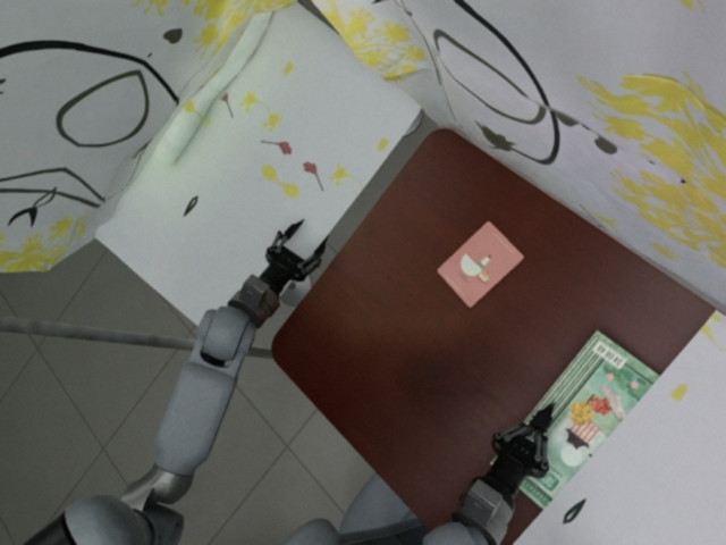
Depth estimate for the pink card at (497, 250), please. approx. 113.1 cm
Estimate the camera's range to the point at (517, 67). approx. 57.6 cm
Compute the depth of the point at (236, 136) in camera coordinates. approx. 130.2 cm
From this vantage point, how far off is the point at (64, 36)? approx. 75.0 cm
